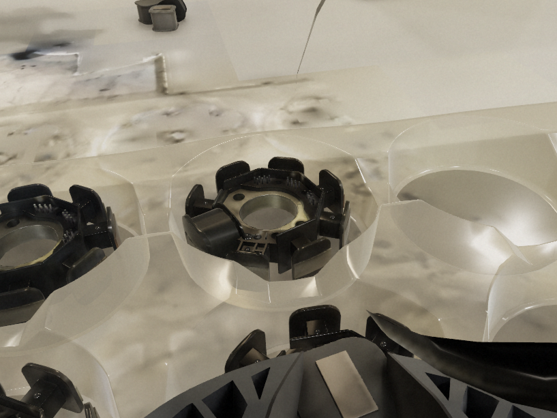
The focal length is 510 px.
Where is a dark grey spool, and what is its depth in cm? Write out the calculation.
Position in the image: (165, 21)
Edges: (161, 4), (166, 31)
Apparent span = √((166 − 161)² + (31 − 4)²) = 27 px
Actual span ≈ 2.9 cm
Distance from the camera = focal length × actual span / apparent span = 510 × 2.9 / 27 = 54.8 cm
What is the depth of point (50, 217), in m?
0.253
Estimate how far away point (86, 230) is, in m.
0.247
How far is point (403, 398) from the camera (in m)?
0.112
